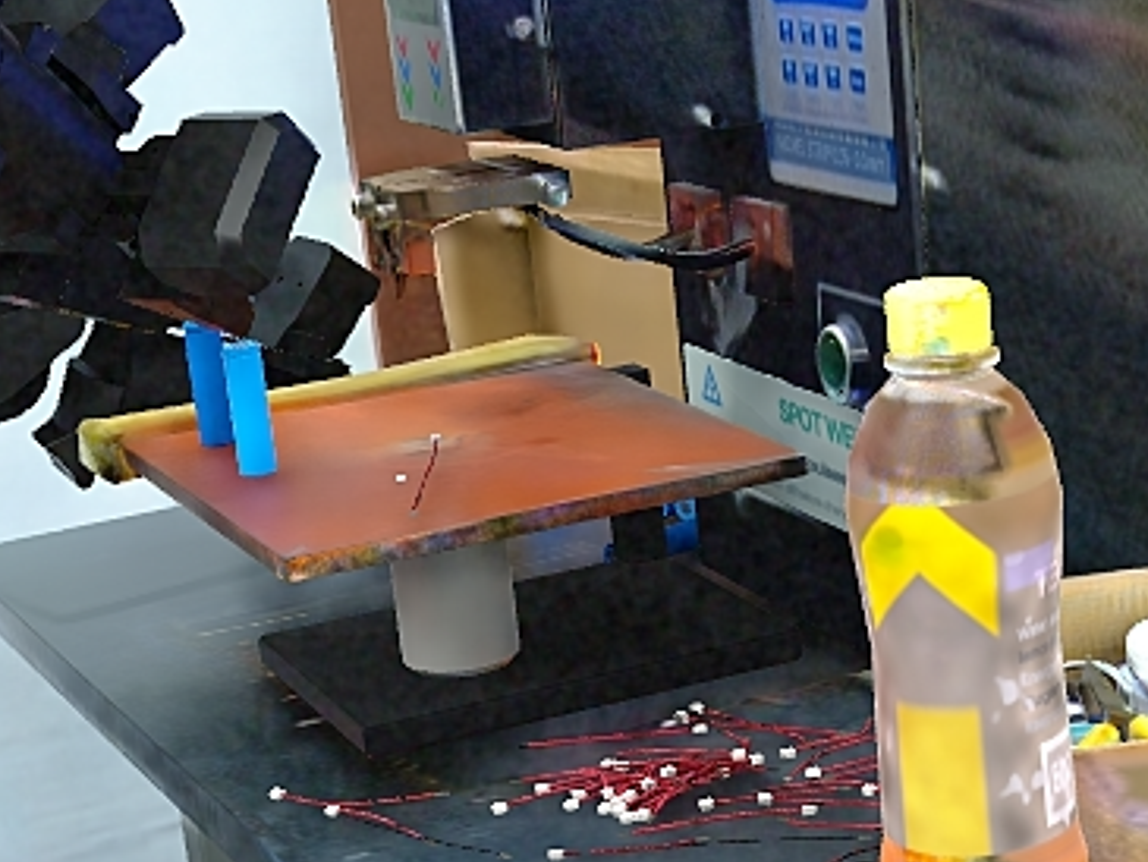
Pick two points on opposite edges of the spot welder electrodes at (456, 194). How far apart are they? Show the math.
Physical size ≈ 7.0 cm
Edges: (371, 244), (523, 157)
Size in pixels = √((523 - 371)² + (244 - 157)²) = 175 px
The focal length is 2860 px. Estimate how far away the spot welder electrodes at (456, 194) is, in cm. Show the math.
Depth = focal length × physical size / size in pixels = 2860 × 7.0 / 175 = 114.4 cm
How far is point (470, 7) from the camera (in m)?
1.06
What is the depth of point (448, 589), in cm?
113.9
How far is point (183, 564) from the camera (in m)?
1.39
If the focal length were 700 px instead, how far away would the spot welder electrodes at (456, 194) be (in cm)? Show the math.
Depth = focal length × physical size / size in pixels = 700 × 7.0 / 175 = 28.0 cm
